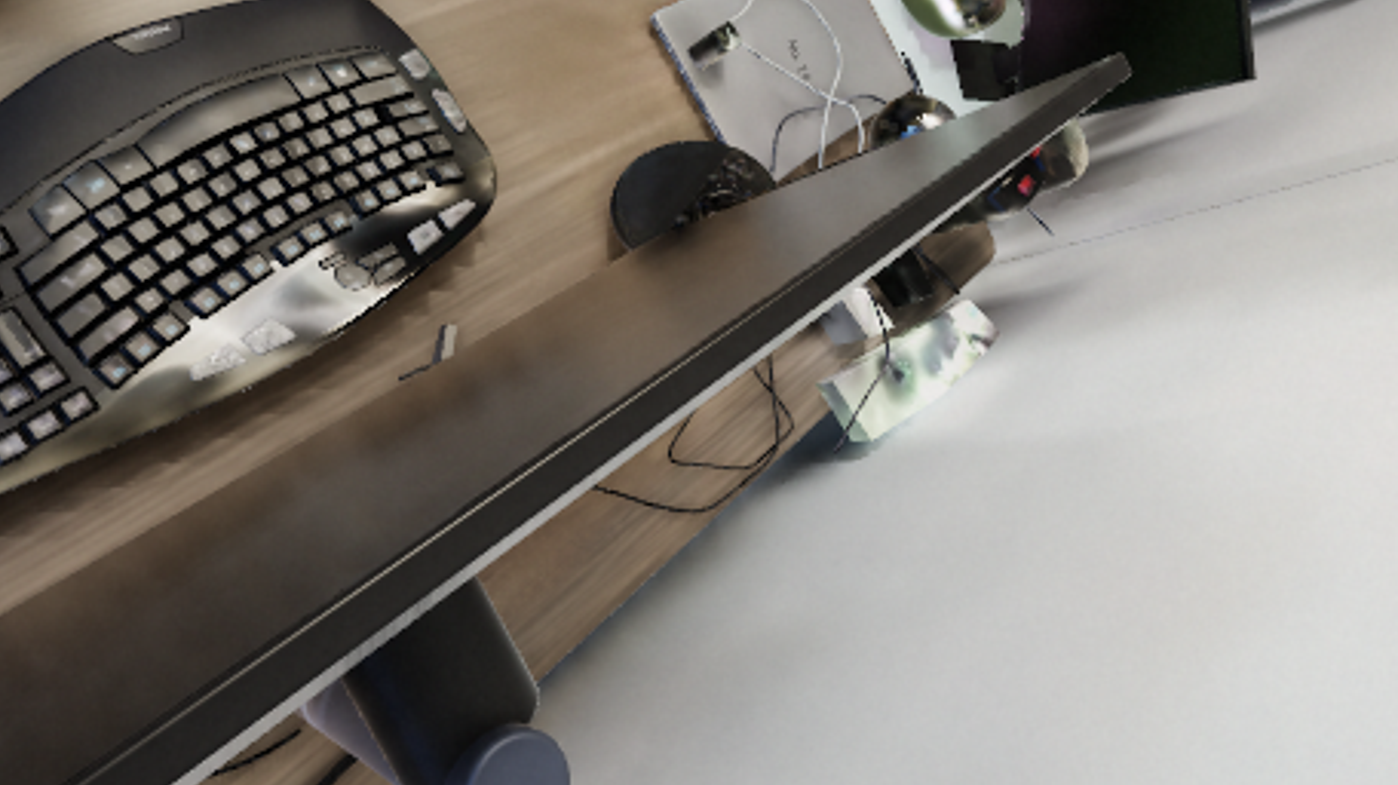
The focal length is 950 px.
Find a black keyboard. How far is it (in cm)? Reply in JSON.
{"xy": [182, 173], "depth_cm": 63.9}
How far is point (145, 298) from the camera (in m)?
0.602
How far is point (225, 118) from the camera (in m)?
0.662
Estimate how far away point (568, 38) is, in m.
0.892
